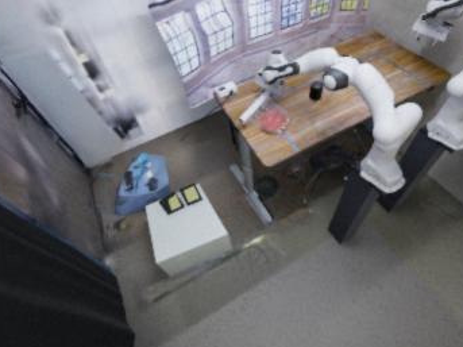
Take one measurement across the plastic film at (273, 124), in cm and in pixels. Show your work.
Real size ≈ 28.5 cm
Edge pixels: (252, 104), (286, 136)
Size in the image = √((286 - 252)² + (136 - 104)²) = 47 px
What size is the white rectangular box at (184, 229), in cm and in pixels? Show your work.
Real size ≈ 54.7 cm
Edge pixels: (169, 194), (198, 263)
Size in the image = √((198 - 169)² + (263 - 194)²) = 75 px
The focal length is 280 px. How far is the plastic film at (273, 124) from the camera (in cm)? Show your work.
Depth = focal length · real size / size in the image = 280 · 28.5 / 47 = 169.8 cm
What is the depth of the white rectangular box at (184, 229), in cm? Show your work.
Depth = focal length · real size / size in the image = 280 · 54.7 / 75 = 204.2 cm
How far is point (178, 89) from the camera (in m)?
2.635
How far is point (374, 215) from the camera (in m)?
2.200
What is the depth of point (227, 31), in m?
1.639
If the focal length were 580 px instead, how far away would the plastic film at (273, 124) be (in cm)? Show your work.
Depth = focal length · real size / size in the image = 580 · 28.5 / 47 = 351.7 cm
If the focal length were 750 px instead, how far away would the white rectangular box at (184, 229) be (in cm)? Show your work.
Depth = focal length · real size / size in the image = 750 · 54.7 / 75 = 547.0 cm
